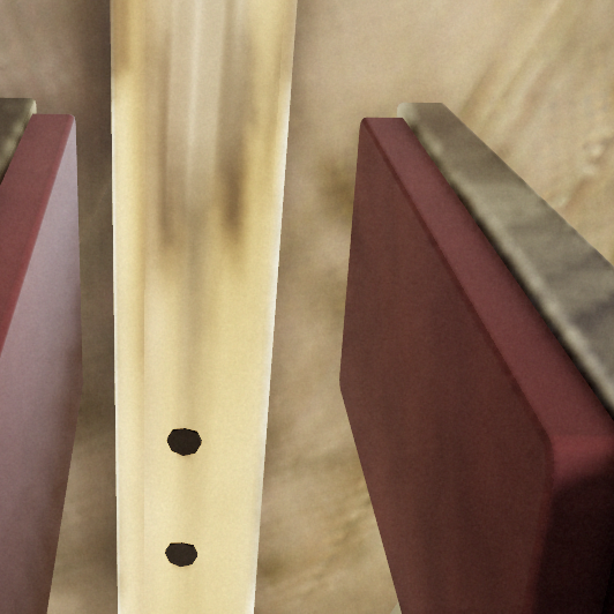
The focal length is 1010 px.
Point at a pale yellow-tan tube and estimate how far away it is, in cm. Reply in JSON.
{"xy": [194, 187], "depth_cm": 8.1}
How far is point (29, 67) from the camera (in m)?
0.09
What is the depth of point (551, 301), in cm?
4.6
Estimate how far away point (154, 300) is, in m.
0.09
